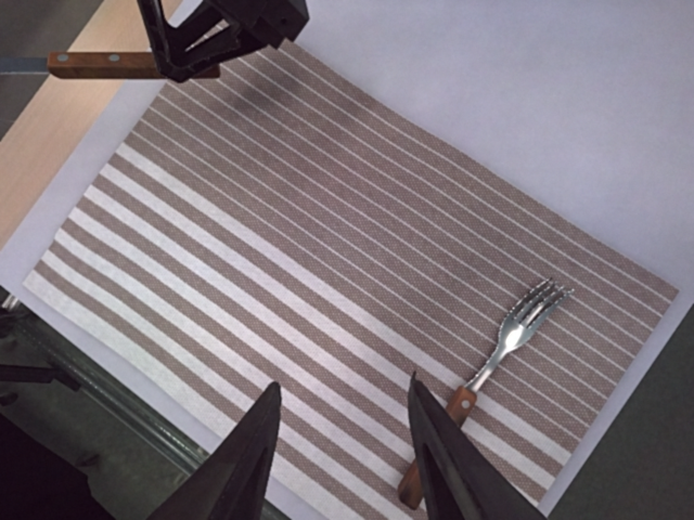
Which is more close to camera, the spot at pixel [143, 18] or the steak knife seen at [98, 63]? The spot at pixel [143, 18] is in front.
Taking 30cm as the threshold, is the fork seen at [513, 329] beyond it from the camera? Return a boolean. False
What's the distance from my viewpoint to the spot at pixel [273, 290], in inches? I'd say 7.6in.
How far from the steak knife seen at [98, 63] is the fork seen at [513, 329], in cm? Best guess: 33.7cm.
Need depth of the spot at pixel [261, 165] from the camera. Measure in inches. It's about 7.8in away.
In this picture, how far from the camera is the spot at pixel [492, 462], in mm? 180mm from the camera.
